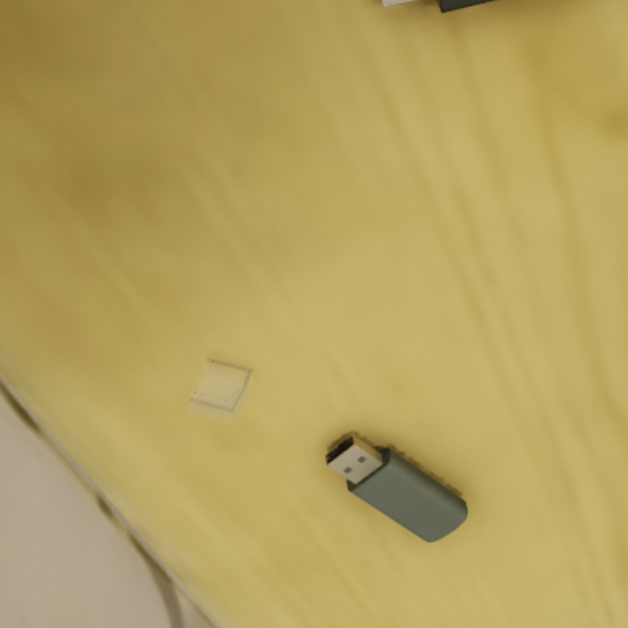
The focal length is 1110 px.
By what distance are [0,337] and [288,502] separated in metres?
0.11

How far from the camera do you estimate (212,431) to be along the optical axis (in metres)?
0.34

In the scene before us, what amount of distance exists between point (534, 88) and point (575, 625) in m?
0.22

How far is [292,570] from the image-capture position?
0.38 metres

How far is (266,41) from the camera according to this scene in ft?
0.86

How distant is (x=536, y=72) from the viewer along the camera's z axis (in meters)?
0.27

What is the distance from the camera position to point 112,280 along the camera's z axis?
30.1cm

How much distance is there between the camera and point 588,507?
36.8cm

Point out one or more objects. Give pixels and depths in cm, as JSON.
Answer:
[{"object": "clear usb drive cap", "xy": [232, 387], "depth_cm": 31.6}, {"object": "blue-gray usb drive", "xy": [387, 491], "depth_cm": 34.4}]

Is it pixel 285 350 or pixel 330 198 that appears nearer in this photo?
pixel 330 198

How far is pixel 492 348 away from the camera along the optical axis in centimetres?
32.4

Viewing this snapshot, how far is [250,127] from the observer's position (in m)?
0.28

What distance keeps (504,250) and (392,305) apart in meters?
0.03

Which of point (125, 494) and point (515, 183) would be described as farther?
point (125, 494)

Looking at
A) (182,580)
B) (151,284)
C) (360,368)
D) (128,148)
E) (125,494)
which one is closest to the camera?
(128,148)

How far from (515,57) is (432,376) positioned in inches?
3.97

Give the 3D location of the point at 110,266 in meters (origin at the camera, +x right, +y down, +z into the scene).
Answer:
(-0.055, -0.013, 0.298)

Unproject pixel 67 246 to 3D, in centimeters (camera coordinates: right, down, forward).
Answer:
(-6.6, -1.8, 29.3)
